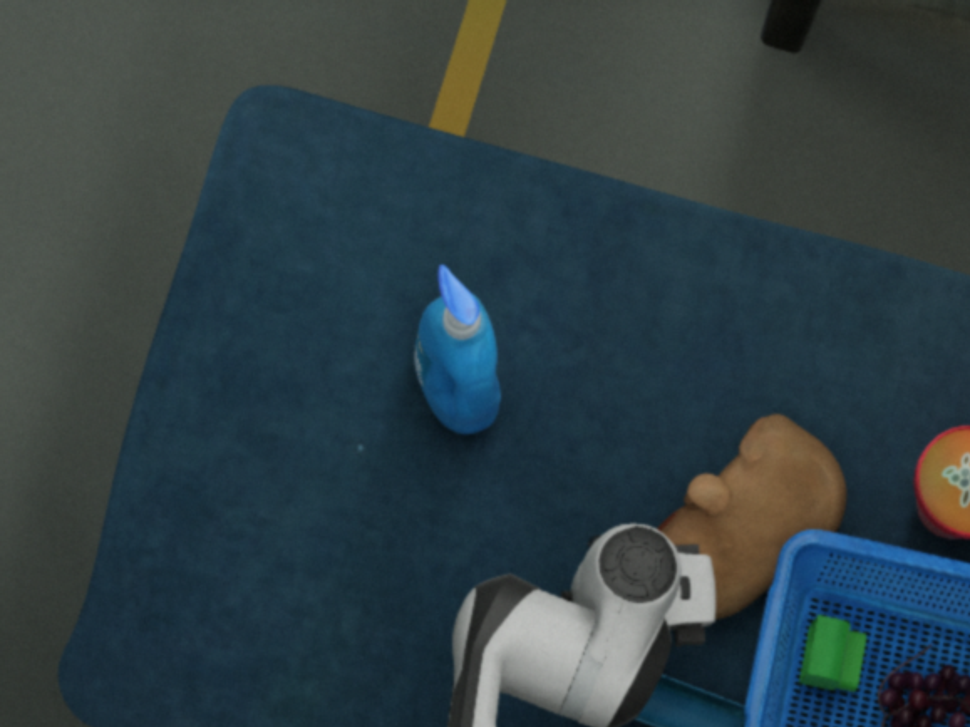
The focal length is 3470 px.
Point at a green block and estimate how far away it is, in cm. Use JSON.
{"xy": [831, 650], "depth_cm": 352.7}
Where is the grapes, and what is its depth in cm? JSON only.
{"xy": [892, 697], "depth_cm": 355.0}
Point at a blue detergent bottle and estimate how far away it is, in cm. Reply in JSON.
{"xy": [473, 386], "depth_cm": 346.3}
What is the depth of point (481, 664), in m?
2.987
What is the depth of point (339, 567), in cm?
358.4
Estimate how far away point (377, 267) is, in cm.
366.1
